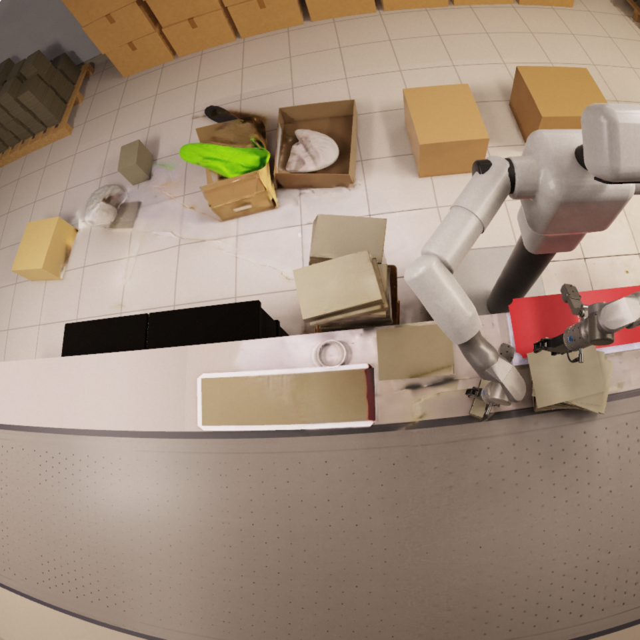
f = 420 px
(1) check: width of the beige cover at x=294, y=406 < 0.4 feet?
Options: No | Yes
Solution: No
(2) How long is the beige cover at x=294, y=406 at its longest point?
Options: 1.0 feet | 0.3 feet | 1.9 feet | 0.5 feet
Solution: 1.9 feet
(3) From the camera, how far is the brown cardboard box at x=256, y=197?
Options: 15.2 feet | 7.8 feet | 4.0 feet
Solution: 7.8 feet
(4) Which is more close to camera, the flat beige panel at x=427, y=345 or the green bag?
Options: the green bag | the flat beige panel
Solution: the flat beige panel
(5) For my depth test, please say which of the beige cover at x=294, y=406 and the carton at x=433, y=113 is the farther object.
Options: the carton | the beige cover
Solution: the carton
